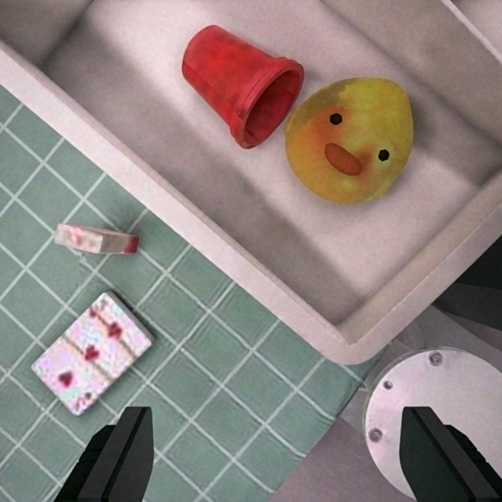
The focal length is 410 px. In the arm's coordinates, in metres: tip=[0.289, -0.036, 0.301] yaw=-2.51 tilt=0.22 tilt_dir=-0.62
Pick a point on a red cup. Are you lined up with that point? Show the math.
Red cup: at (257, 97)
Where the gripper would land: (278, 321)
Error right in the picture ~ -0.005 m
Error up in the picture ~ 0.098 m
Picture right, in the arm's axes = (cos(yaw), sin(yaw)) = (cos(-2.51), sin(-2.51)) = (-0.807, -0.590)
Picture up, in the arm's axes = (-sin(yaw), cos(yaw)) = (0.590, -0.807)
Move = error right * picture right + error up * picture up = -0.005 * (-0.807, -0.590) + 0.098 * (0.590, -0.807) = (0.062, -0.076) m
Goal = tip + move = (0.289, -0.036) + (0.062, -0.076) = (0.351, -0.112) m
Distance to move = sqrt(0.062**2 + (-0.076)**2) = 0.098 m
Lined up (within 0.02 m)? 0.098 >= 0.02, so no
